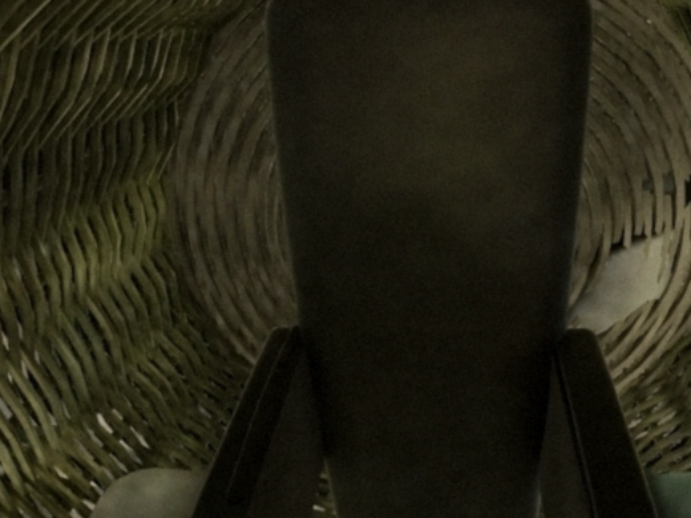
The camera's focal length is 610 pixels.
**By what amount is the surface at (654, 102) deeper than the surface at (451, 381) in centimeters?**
Roughly 7.4 centimetres

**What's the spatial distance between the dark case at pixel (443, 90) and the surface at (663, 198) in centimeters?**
Roughly 13.2 centimetres

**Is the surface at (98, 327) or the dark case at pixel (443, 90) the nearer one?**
The dark case at pixel (443, 90)

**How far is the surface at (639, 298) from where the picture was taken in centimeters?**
Roughly 17.5 centimetres

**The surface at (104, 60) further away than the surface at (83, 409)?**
No

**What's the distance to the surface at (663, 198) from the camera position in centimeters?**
Roughly 16.2 centimetres

